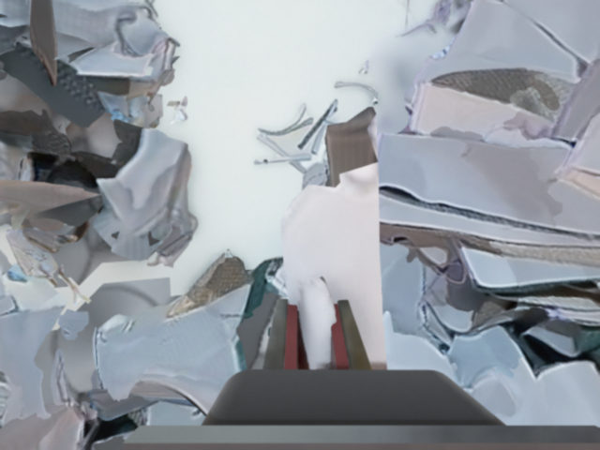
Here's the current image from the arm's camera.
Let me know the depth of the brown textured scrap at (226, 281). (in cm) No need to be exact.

Close to 38 centimetres.

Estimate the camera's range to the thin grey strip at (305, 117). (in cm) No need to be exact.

40 centimetres from the camera.

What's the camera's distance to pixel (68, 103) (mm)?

Around 250 millimetres.

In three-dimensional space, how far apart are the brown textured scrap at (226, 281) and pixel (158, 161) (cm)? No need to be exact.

Best guess: 14 centimetres.

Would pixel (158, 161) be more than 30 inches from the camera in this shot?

No.

